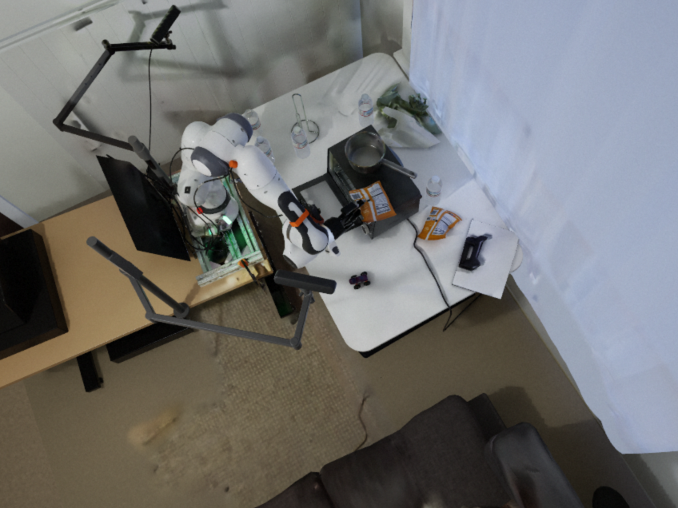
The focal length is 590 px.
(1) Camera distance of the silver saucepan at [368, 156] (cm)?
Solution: 227
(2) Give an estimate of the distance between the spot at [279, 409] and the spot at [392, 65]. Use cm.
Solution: 172
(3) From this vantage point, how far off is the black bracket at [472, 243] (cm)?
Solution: 232
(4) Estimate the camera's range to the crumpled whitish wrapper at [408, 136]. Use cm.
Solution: 249
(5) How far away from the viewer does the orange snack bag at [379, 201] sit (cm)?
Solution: 218
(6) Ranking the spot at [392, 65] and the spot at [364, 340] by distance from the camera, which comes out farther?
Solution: spot at [392, 65]
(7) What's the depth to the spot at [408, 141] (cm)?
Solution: 250
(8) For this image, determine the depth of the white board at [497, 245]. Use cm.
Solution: 233
